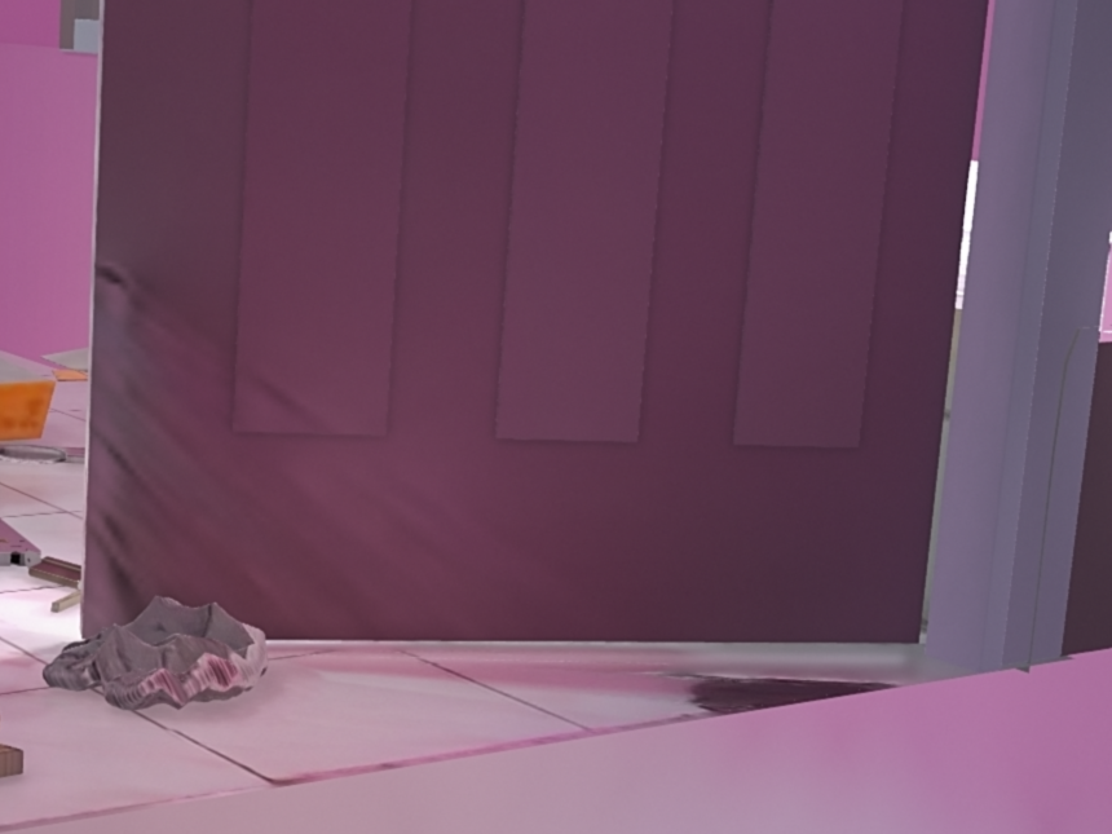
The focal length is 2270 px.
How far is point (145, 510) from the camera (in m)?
1.930
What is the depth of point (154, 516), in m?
1.933
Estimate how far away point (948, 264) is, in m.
2.045
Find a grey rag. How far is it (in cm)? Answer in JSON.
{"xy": [184, 640], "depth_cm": 180.1}
